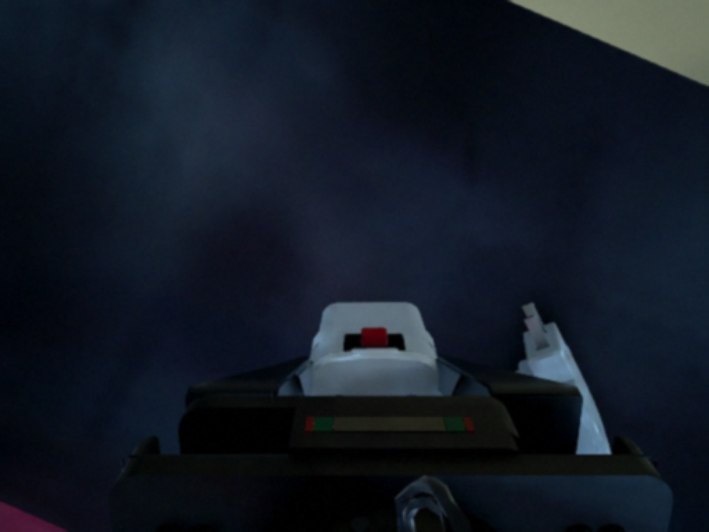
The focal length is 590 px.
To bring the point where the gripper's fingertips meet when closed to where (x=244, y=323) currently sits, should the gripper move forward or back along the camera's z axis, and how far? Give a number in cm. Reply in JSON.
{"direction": "forward", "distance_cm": 10.5}

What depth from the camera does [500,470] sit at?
0.346ft

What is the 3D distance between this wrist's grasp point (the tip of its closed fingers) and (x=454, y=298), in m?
0.092

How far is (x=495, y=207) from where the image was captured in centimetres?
26.6

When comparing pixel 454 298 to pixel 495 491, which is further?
pixel 454 298

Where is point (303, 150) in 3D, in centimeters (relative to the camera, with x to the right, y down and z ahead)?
(-2.3, -5.3, 27.1)

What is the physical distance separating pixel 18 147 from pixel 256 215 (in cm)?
12.6

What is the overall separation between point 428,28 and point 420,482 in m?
0.216

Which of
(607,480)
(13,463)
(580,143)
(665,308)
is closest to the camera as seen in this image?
(607,480)

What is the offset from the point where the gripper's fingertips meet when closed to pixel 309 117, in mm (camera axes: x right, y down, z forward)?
(-27, -107, 56)

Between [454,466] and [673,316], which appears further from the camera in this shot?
[673,316]

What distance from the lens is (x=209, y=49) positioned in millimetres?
260

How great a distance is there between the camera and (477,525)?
10.4 cm

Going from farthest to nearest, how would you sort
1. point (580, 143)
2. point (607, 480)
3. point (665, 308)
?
point (665, 308), point (580, 143), point (607, 480)

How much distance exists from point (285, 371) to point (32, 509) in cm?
34.5

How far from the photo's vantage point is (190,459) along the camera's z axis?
10.9 cm

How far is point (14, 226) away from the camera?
31.4 centimetres

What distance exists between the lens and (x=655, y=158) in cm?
24.7

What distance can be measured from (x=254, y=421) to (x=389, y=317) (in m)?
0.088

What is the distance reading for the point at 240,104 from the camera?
267 mm

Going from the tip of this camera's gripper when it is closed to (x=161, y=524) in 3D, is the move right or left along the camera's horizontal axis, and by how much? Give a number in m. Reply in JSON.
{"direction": "left", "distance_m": 0.042}

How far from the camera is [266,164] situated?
0.276 m

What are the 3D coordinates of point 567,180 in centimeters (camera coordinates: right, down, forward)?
(9.3, -3.7, 25.6)

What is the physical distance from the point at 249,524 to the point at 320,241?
0.623 feet

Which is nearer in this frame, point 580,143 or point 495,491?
point 495,491

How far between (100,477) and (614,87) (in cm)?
36.8

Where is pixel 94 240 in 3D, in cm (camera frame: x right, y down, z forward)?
(-13.7, -1.4, 30.9)
